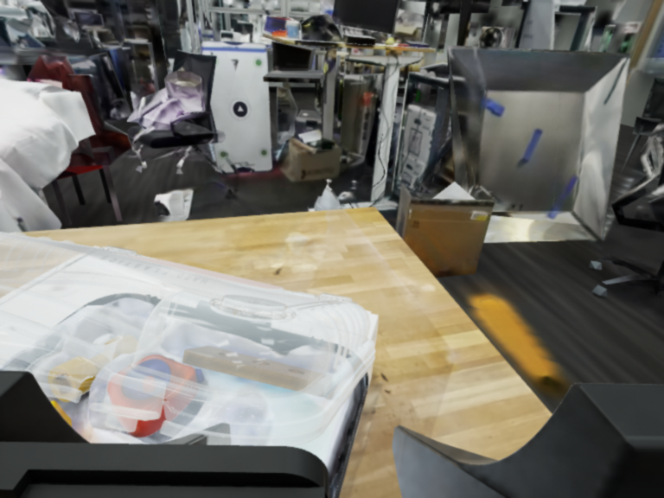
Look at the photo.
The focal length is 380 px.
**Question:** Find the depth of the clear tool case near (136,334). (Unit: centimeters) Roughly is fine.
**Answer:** I'd estimate 17cm.

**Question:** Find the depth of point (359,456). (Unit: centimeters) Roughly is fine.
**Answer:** I'd estimate 41cm.

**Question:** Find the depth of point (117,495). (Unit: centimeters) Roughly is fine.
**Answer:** I'd estimate 4cm.

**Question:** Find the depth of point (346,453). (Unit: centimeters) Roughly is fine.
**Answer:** I'd estimate 27cm.

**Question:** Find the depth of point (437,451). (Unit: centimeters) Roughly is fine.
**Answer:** I'd estimate 10cm.

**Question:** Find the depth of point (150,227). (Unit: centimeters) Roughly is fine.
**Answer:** I'd estimate 83cm.

